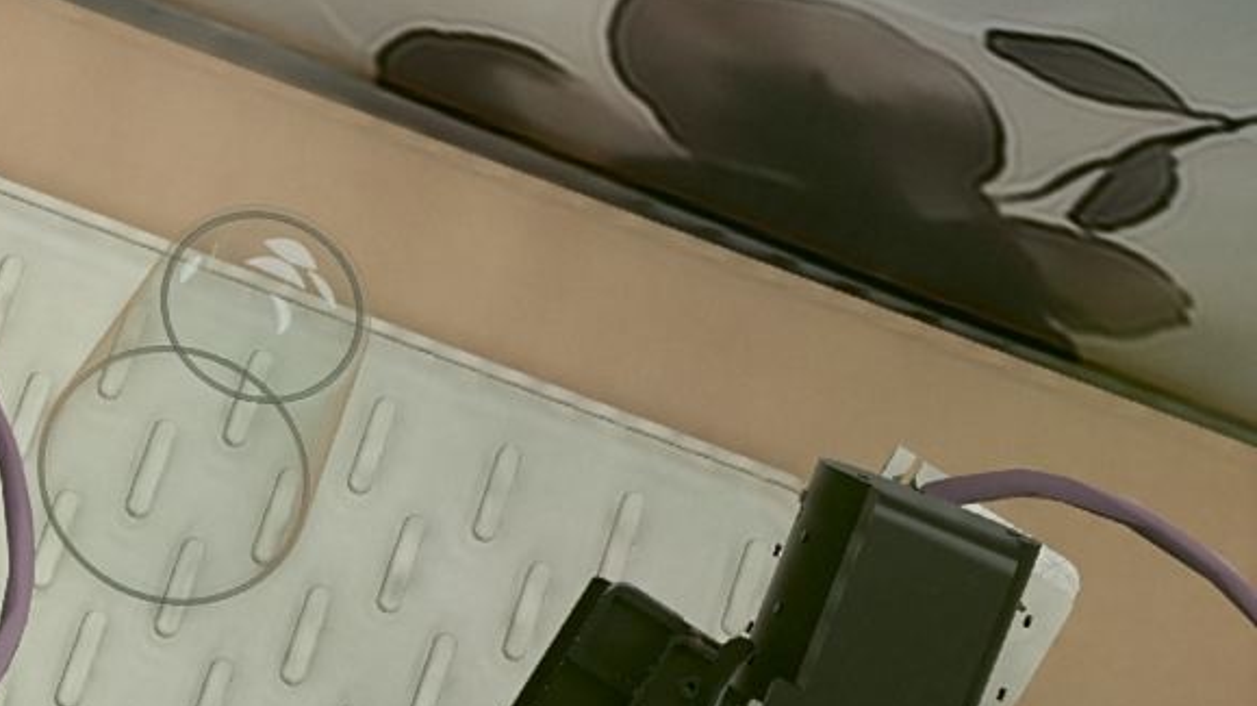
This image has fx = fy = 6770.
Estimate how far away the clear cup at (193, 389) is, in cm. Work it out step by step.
True span ≈ 7.9 cm
Opposite edges: (108, 328), (318, 481)
Span in the image = sqrt((318 - 108)^2 + (481 - 328)^2) = 260 px
Depth = focal length * true span / span in the image = 6770 * 7.9 / 260 = 205.7 cm
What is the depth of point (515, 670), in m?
2.07
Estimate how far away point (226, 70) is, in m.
2.13
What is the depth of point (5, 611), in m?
1.67
